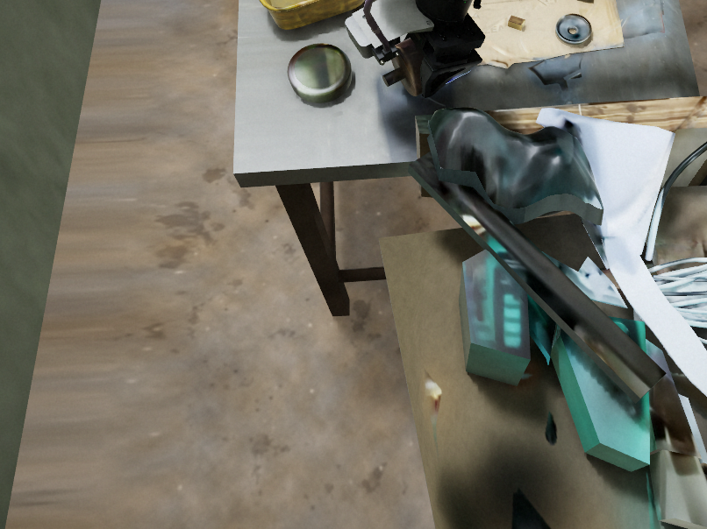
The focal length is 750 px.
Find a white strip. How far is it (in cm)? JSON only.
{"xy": [645, 293], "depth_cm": 77.1}
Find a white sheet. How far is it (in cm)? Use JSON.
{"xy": [639, 175], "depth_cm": 78.6}
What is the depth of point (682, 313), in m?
0.794
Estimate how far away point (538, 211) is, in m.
0.749
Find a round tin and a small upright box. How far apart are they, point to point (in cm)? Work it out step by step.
Round tin: at (321, 71), depth ≈ 90.6 cm
Small upright box: at (496, 293), depth ≈ 72.0 cm
Gap in the image plane ≈ 31.7 cm
Depth gap = 90.6 − 72.0 = 18.6 cm
Distance = √(gap in the image plane² + depth gap²) = √(31.7² + 18.6²) = 36.8 cm
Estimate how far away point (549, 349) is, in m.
0.749
